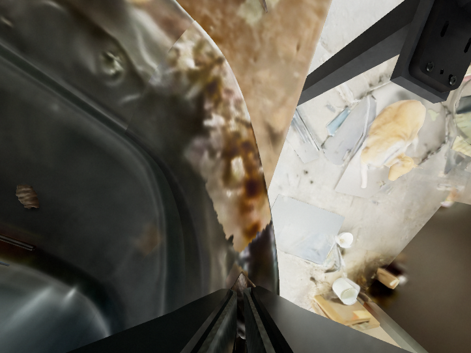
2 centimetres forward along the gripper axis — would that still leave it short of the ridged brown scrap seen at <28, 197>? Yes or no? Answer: yes
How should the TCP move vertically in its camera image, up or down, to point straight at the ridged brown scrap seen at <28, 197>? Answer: up
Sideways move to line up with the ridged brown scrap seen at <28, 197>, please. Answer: left by 12.4 centimetres
